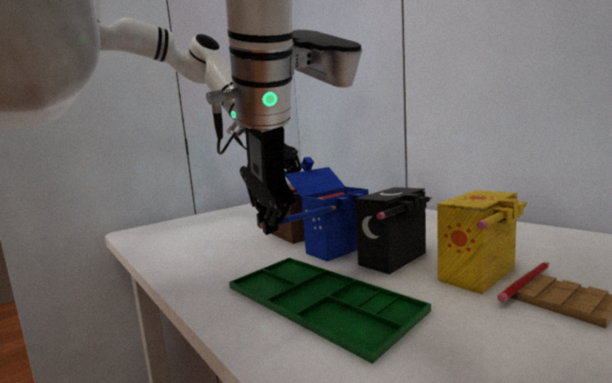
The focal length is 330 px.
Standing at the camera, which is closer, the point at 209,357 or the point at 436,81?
the point at 209,357

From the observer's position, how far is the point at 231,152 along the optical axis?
97.5cm

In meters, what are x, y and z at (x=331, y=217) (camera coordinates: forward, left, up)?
(0.510, -0.040, -0.040)

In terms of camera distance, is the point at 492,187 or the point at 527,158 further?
the point at 492,187

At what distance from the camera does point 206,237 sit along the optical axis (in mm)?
693

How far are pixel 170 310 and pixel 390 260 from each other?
0.293 metres

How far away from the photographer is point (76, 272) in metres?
0.762

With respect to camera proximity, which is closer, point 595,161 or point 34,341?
point 595,161

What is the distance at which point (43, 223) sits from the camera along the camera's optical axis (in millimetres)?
716

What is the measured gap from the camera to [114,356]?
0.827 metres

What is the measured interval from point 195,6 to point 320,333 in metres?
0.889

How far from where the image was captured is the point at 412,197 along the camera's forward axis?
454 mm

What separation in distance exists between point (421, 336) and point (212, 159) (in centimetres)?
76.5

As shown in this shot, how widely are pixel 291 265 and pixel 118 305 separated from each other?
22.57 inches

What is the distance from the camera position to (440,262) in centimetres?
41.5

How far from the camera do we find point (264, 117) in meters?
0.312

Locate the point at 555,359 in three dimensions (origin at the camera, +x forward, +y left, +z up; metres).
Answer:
(0.272, -0.205, -0.138)
